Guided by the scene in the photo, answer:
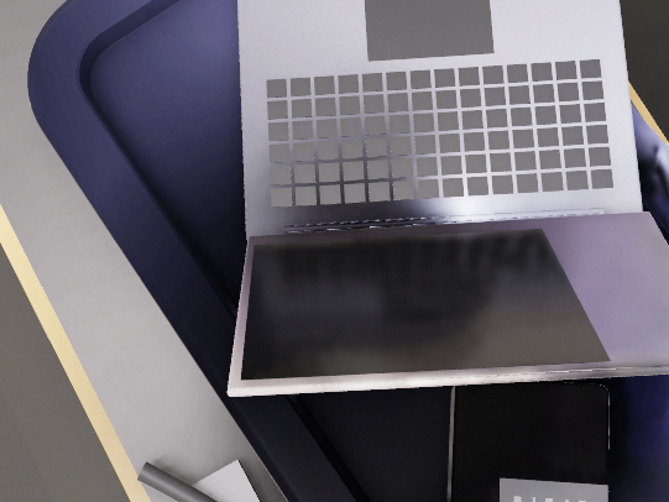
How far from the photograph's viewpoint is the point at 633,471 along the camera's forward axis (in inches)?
36.12

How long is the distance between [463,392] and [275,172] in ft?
0.741

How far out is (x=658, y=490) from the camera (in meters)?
0.914

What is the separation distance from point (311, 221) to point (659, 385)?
290mm

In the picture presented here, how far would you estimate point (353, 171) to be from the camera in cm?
95.7

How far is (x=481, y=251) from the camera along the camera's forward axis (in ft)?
2.930

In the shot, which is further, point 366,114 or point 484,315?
point 366,114

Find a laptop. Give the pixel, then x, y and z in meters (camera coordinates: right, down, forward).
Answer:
[469, 106], at (0.106, -0.113, 0.967)

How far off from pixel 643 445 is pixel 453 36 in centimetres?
34.8

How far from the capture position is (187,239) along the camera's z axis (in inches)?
37.76

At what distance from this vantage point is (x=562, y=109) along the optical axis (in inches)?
37.97

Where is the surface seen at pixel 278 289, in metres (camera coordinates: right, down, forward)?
(-0.039, 0.027, 0.857)

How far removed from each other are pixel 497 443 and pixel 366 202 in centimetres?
21.0

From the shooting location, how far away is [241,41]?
0.985 metres

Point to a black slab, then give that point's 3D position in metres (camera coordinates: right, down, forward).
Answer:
(552, 470), at (0.154, 0.155, 0.874)

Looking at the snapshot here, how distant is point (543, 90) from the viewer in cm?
96.8

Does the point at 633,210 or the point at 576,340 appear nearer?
the point at 576,340

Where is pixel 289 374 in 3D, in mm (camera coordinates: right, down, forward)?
(-27, 76, 757)

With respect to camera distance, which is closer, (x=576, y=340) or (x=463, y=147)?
(x=576, y=340)
